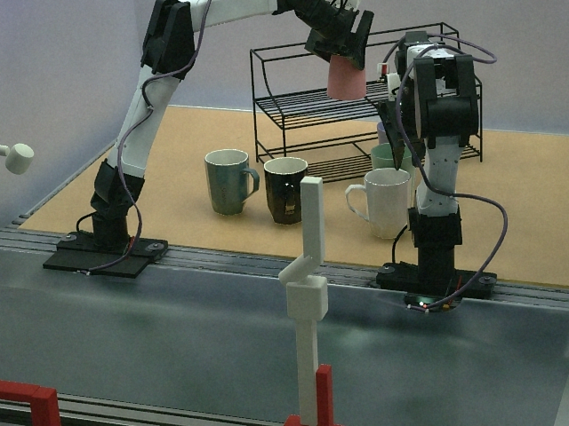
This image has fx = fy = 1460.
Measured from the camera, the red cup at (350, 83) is 9 feet away.
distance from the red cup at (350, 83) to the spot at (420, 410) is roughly 3 feet
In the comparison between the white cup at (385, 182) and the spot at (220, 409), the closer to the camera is the spot at (220, 409).
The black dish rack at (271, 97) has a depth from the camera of 9 feet.
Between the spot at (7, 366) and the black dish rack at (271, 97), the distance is 3 feet.
